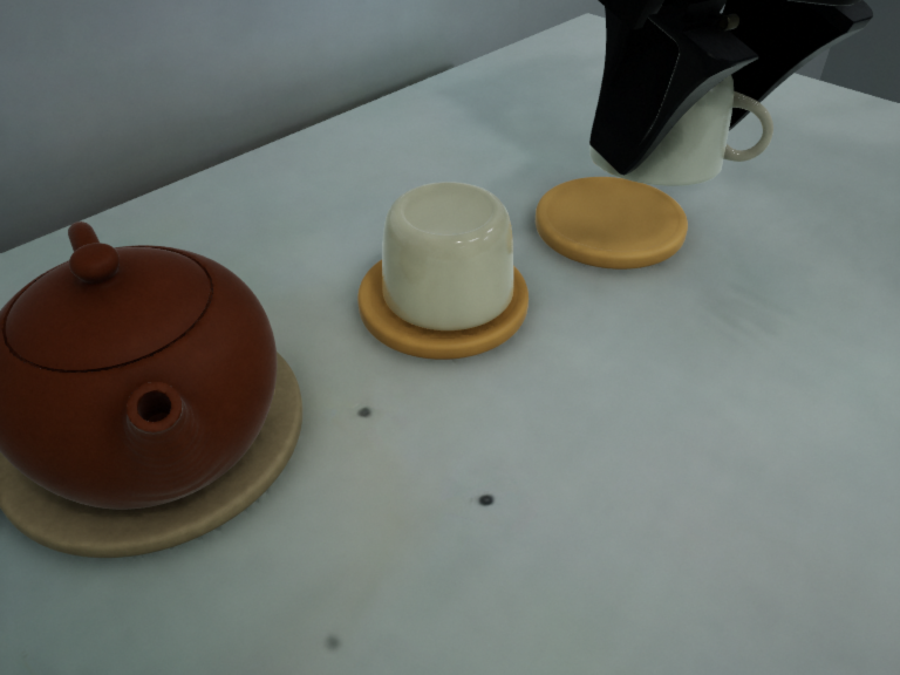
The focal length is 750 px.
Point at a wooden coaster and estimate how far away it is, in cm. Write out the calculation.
Position in the image: (577, 210)
Endpoints: (535, 223), (687, 223)
Size in pixels = 687 - 535 = 152 px
Physical size ≈ 7.3 cm
Distance from the camera = focal length * physical size / size in pixels = 750 * 7.3 / 152 = 36.0 cm
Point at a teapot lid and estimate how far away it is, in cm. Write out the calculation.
Position in the image: (59, 327)
Endpoints: (11, 307), (205, 307)
Size in pixels = 205 - 11 = 194 px
Physical size ≈ 5.5 cm
Distance from the camera = focal length * physical size / size in pixels = 750 * 5.5 / 194 = 21.3 cm
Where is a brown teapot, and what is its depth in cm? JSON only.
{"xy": [106, 438], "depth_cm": 20.2}
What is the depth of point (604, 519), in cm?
24.5
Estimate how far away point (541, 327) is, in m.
0.317
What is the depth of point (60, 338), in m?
0.205
